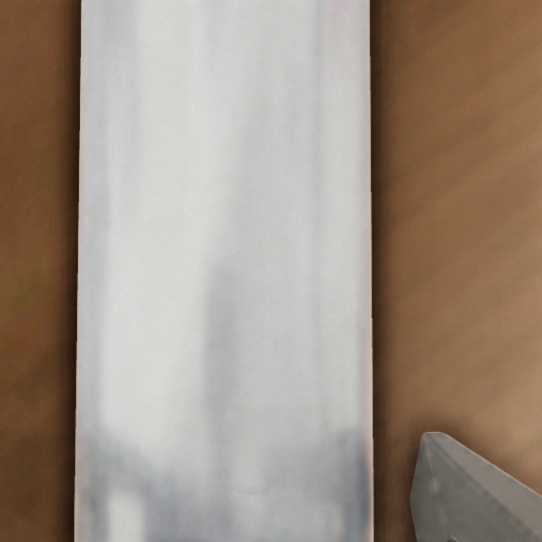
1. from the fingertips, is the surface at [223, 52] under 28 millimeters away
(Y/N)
N
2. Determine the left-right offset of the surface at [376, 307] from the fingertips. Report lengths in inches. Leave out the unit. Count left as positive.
-1.2
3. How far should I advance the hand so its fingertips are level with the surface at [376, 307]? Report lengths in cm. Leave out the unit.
1.8
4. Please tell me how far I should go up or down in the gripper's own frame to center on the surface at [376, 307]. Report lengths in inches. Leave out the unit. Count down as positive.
-0.6
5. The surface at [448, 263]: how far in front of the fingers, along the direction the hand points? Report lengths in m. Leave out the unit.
0.022
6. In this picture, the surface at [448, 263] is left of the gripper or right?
right
